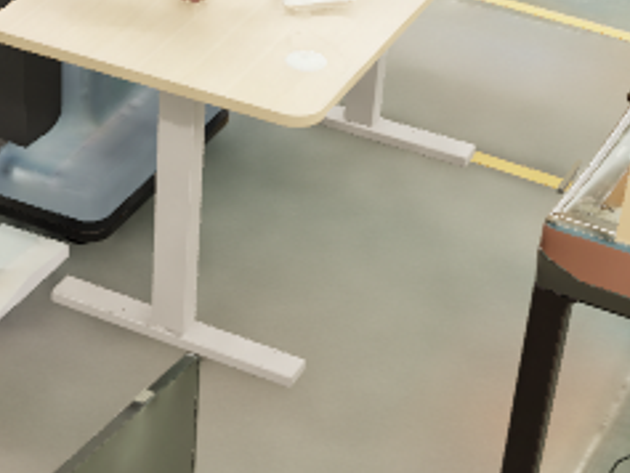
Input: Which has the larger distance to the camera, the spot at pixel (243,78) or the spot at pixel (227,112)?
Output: spot at pixel (227,112)
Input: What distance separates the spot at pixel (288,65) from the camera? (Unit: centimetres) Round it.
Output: 340
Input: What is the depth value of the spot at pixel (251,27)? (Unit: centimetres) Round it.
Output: 351
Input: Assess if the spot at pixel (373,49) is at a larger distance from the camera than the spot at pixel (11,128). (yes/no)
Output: no
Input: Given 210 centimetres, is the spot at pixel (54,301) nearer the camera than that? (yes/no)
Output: no
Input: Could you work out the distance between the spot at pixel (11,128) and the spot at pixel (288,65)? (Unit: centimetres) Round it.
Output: 91
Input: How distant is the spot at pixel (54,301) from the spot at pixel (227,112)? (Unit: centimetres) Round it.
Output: 81
